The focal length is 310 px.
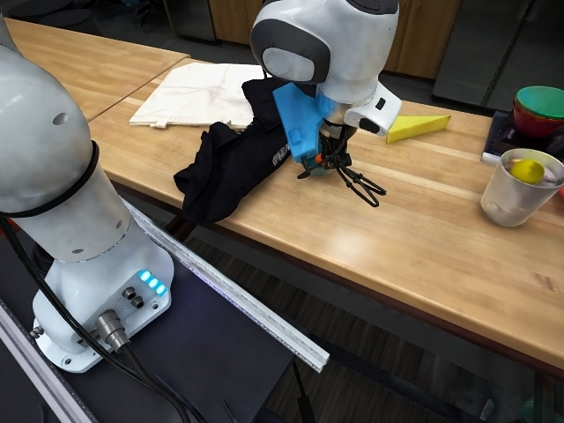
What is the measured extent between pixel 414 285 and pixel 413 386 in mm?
678

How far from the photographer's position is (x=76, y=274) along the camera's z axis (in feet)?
1.35

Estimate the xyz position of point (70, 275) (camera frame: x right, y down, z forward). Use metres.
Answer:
(-0.282, 0.085, 0.416)

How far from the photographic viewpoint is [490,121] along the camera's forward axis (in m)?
0.82

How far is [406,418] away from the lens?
1.26 metres

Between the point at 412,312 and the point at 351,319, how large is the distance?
988 millimetres

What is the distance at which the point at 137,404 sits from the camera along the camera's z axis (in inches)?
17.09

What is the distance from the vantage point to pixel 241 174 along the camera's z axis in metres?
0.69

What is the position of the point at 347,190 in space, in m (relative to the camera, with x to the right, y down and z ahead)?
(0.146, -0.046, 0.695)

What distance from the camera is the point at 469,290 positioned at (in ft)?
1.73

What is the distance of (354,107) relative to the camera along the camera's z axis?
17.59 inches

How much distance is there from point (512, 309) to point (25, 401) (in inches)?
29.49

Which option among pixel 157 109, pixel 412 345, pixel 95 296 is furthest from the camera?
pixel 412 345

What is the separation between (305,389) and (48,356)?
1.14 metres

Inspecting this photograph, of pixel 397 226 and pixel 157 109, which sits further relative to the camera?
pixel 157 109

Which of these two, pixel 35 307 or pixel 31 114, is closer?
pixel 31 114

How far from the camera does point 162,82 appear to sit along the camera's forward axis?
1.07m
